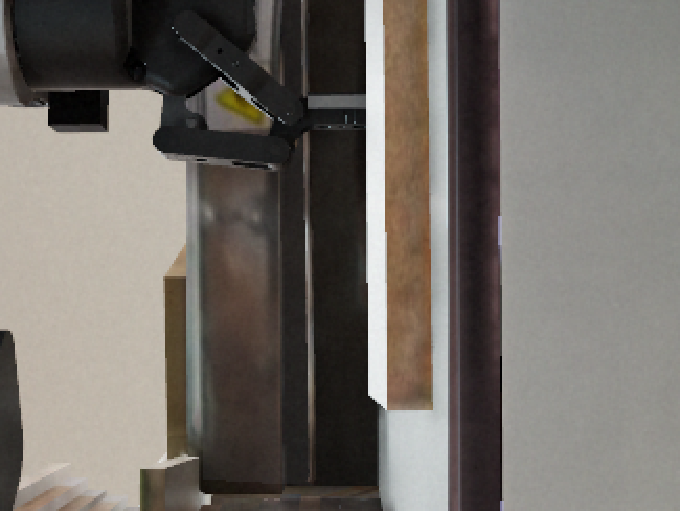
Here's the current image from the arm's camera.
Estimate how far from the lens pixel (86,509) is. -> Looks like 895 mm.
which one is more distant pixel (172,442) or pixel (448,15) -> Probably pixel (172,442).
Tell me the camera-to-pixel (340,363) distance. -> 1004 mm, roughly.
